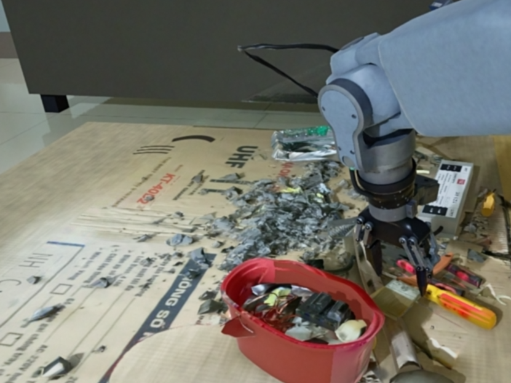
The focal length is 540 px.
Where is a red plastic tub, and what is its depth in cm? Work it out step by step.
Location: (348, 358)
Edges: (222, 298), (371, 352)
Span in pixels = √((371 - 222)² + (352 - 298)²) = 158 px
Actual span ≈ 18.7 cm
Distance = focal length × actual span / span in pixels = 540 × 18.7 / 158 = 63.9 cm
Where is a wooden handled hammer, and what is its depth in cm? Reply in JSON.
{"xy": [399, 332], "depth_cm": 67.3}
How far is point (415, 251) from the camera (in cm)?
64.3
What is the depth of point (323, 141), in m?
1.27
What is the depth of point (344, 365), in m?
0.60
